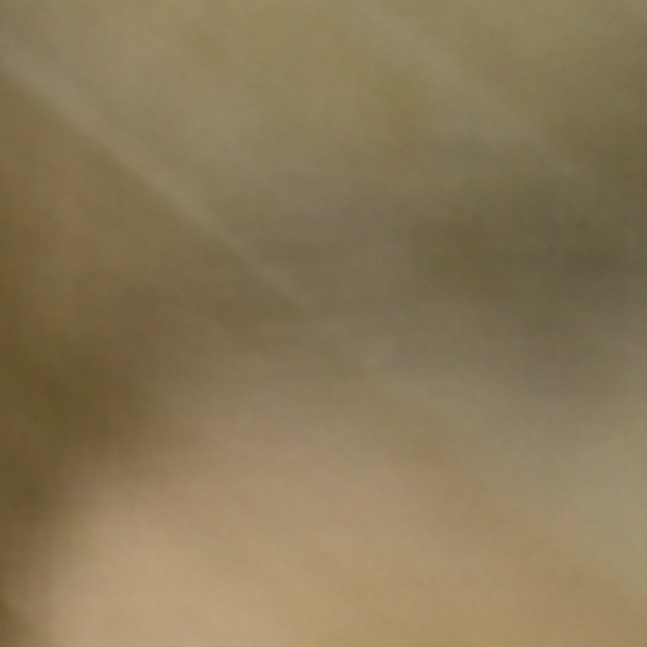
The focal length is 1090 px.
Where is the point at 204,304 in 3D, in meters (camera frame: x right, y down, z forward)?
(-0.023, -0.004, 0.216)

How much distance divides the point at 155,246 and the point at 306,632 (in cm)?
8.1

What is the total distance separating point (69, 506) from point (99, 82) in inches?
3.29

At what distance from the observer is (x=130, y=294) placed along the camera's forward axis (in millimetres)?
216

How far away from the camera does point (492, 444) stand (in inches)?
8.38

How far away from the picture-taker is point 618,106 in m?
0.217

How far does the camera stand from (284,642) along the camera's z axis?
0.211m

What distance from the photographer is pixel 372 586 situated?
211 mm

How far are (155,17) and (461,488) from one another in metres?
0.111

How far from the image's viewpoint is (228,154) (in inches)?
8.57

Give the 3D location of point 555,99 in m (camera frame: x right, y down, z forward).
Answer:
(0.046, -0.045, 0.217)

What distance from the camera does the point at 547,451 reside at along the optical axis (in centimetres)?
21.3

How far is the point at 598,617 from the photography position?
0.689ft

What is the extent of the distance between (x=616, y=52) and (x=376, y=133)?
5.1 cm

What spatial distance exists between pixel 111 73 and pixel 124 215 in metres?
0.029

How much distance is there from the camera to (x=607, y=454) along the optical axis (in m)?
0.212

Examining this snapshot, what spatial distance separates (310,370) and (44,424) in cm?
5.3

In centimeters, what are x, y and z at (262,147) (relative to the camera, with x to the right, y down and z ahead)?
(-1.2, -3.5, 21.8)
